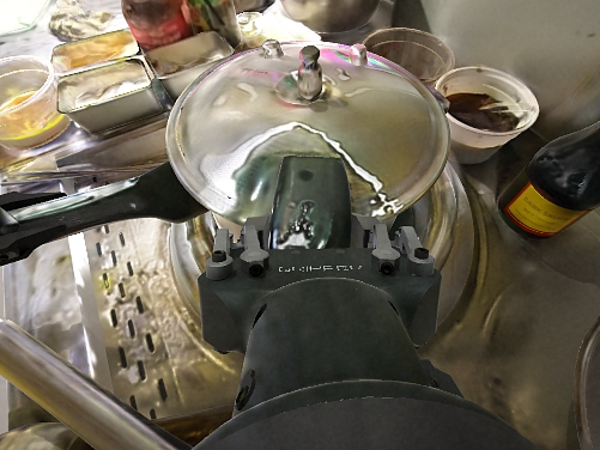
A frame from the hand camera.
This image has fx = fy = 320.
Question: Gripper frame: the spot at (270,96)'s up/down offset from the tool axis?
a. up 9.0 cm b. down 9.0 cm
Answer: a.

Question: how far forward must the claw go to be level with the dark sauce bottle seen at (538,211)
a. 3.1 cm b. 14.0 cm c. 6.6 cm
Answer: b.

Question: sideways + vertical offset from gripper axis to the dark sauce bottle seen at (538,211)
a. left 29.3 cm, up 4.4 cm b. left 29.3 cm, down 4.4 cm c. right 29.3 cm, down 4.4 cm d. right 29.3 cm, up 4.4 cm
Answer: c.

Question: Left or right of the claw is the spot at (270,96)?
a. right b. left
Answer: b.

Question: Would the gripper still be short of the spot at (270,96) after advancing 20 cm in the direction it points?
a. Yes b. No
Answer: b.

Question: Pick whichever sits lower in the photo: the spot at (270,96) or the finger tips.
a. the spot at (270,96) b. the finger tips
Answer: b.

